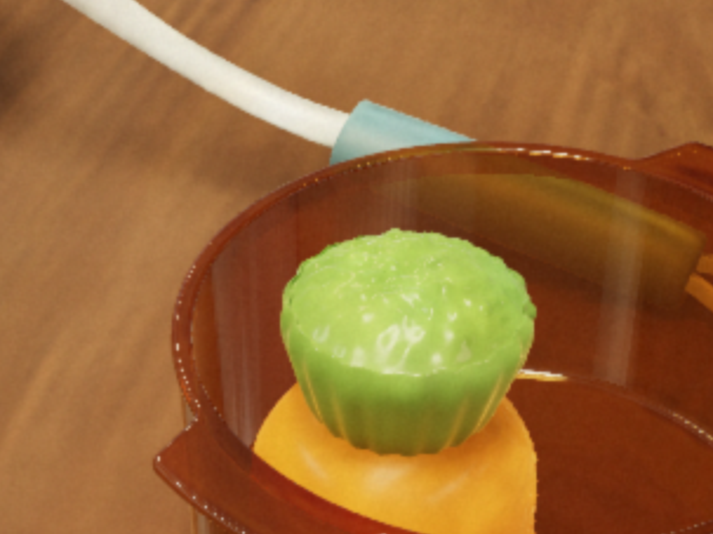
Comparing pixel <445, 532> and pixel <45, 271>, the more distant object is pixel <45, 271>.
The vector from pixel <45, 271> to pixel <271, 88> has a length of four centimetres.
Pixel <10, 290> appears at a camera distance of forty-three centimetres.
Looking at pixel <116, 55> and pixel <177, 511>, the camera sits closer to pixel <177, 511>.
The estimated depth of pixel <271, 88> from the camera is forty-four centimetres.
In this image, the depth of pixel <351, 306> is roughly thirty-five centimetres.
